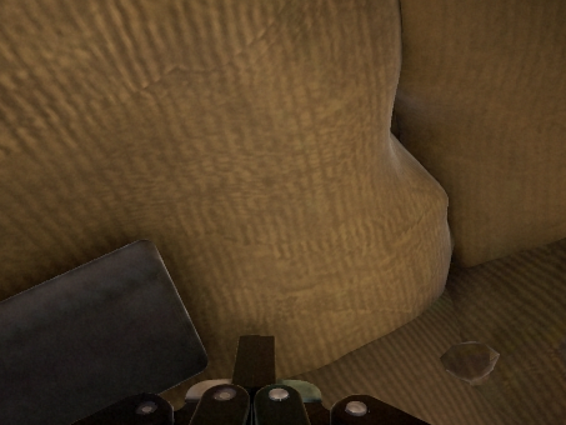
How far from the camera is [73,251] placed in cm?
14.6

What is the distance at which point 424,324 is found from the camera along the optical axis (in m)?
0.20

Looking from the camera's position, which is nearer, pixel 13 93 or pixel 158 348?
pixel 13 93

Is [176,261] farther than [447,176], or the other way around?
[447,176]

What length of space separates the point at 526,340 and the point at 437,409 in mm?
44

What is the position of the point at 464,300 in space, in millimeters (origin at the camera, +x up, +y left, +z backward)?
(-38, -78, -217)

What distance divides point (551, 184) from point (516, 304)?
48mm

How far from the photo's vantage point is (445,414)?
0.17m

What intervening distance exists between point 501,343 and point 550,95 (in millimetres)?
90

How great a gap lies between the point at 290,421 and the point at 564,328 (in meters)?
0.12

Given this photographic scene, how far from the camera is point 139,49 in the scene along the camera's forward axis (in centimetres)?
10.9

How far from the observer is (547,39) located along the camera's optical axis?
15.7 centimetres

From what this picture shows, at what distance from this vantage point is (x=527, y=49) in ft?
0.52

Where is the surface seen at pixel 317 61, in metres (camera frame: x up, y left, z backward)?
(0.039, -0.009, -0.130)

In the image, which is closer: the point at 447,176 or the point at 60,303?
the point at 60,303

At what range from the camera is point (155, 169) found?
0.14 m

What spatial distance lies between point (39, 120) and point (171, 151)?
0.04 meters

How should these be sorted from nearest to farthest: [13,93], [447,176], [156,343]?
[13,93]
[156,343]
[447,176]

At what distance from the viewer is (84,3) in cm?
9.8

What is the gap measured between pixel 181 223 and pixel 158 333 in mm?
34

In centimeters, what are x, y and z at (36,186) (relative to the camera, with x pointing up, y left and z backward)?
(0.6, 6.2, -12.5)

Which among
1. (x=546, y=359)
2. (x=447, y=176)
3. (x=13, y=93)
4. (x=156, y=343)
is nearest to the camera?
(x=13, y=93)

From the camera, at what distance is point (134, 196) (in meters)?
0.14
